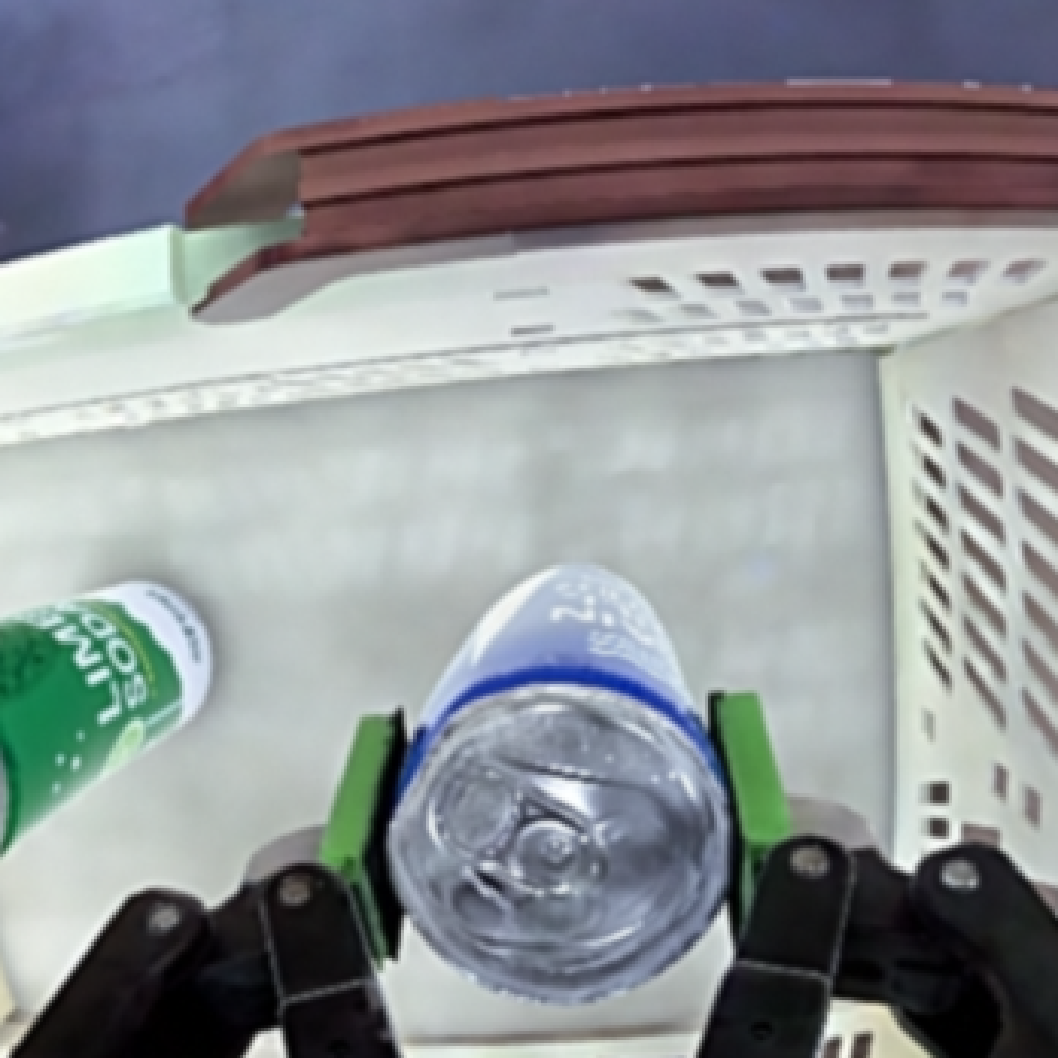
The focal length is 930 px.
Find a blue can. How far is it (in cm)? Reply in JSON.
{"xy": [521, 874], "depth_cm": 12.4}
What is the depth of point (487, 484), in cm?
29.4
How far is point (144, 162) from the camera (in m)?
1.17
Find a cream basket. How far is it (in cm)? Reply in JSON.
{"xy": [259, 442], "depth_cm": 29.5}
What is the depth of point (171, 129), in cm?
116.5
